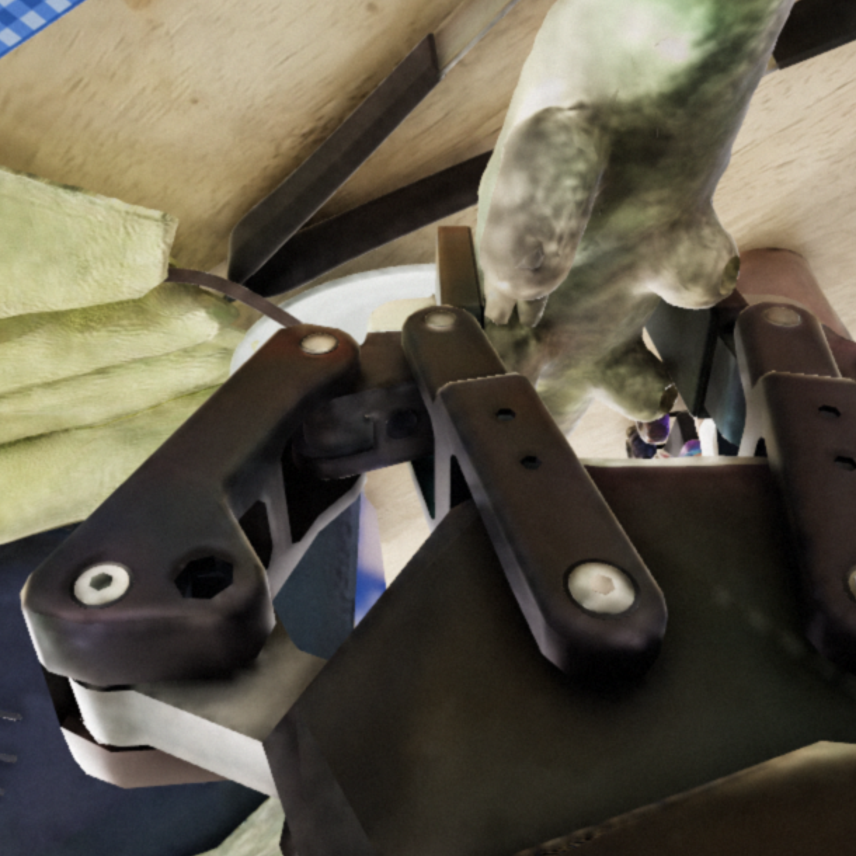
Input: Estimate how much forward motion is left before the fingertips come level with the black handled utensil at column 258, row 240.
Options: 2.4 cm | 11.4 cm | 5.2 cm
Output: 11.4 cm
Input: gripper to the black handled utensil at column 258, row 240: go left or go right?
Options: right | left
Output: left
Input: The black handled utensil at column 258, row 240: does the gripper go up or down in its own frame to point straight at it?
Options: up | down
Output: down
